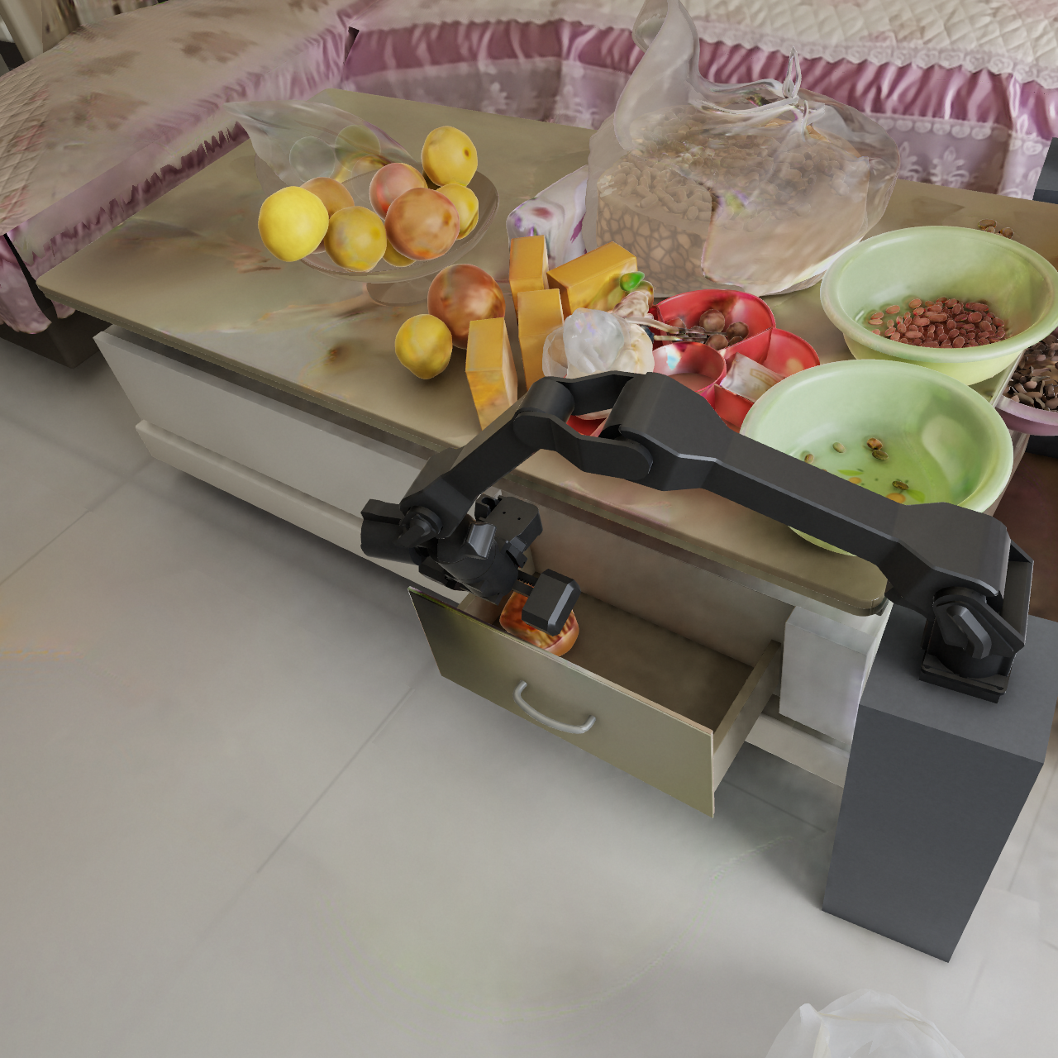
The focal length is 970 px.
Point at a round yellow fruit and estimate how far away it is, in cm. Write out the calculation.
Location: (358, 230)
Edge pixels: (346, 269), (365, 208)
Apparent size = √((365 - 346)² + (269 - 208)²) = 64 px
Physical size ≈ 7.5 cm
Distance from the camera = focal length · physical size / apparent size = 970 · 7.5 / 64 = 113.7 cm
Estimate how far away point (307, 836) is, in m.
1.295
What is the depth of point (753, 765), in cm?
126.7
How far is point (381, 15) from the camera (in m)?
2.248
